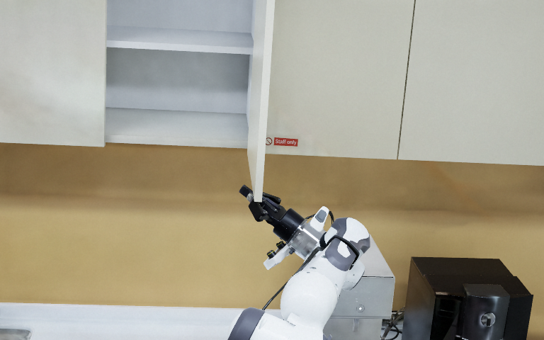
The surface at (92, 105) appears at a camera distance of 2.41 metres.
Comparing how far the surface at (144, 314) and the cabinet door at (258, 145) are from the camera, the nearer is the cabinet door at (258, 145).
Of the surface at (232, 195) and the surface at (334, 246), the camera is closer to the surface at (334, 246).
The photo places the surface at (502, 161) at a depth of 2.55 metres.
